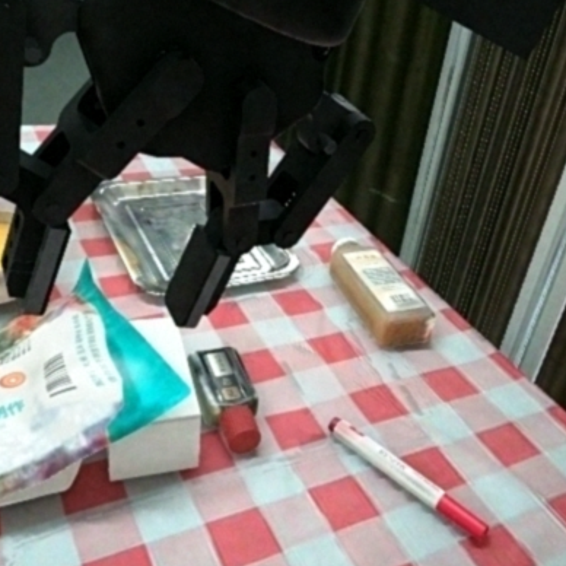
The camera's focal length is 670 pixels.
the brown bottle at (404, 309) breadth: 2.5in
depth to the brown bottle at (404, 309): 25.6in
